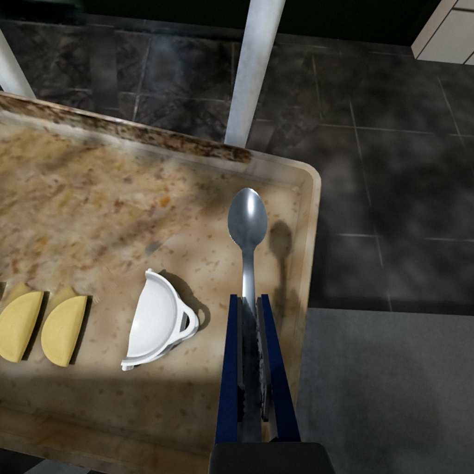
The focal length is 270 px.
Query: How much approach distance remains between the fingertips and the white plastic dough press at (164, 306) (inches)?
Result: 2.6
Query: What's the along-axis gap between the gripper tips and the raw pastry at (15, 322) (inches)?
Result: 2.1
Query: On which side, left or right, of the fingers is the raw pastry at (15, 322)?
Result: left
Query: I need to line up with the white plastic dough press. How far sideways (inches)? Positive means right.
Result: -2.7
Query: Teleop question: on the wrist feed, do I drive up or down to aim at the raw pastry at (15, 322)?
Result: down
